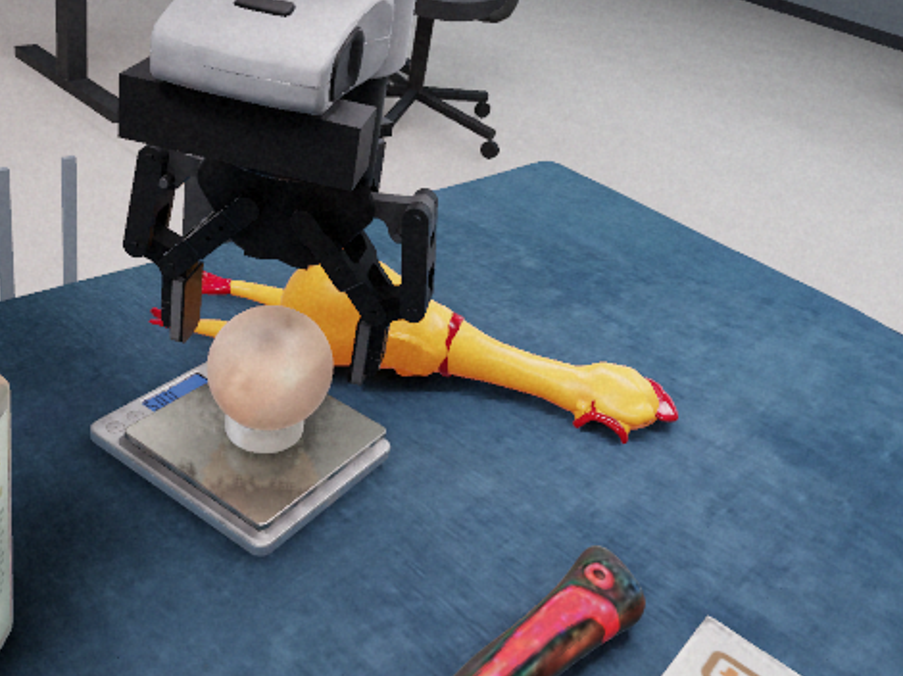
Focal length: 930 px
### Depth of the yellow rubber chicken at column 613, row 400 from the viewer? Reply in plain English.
In this image, the depth of the yellow rubber chicken at column 613, row 400 is roughly 57.5 centimetres.

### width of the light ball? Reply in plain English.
The real width of the light ball is roughly 6.0 centimetres.

